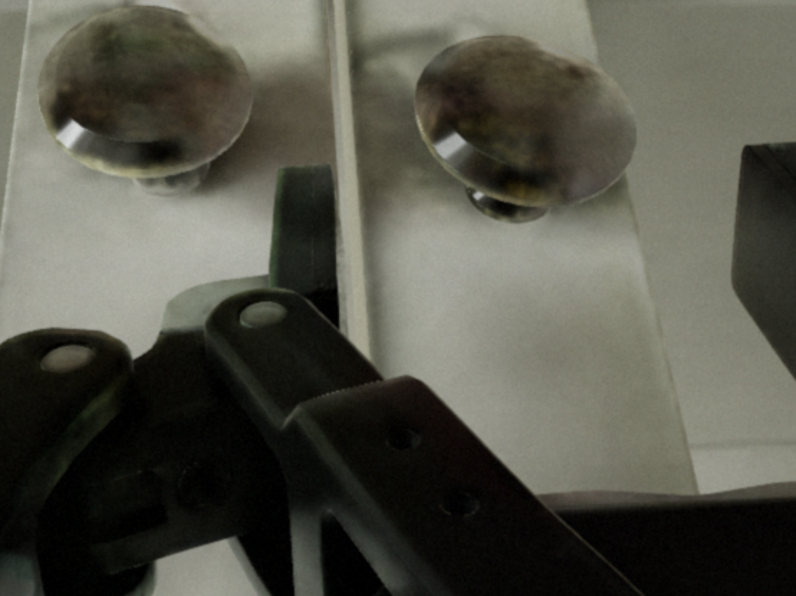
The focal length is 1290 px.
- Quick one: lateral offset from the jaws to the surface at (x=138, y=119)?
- Left 55 millimeters.
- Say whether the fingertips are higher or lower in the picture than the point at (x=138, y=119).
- Lower.
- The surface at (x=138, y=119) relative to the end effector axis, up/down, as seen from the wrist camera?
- Up 6 millimeters.
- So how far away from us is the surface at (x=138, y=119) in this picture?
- 186 millimeters.
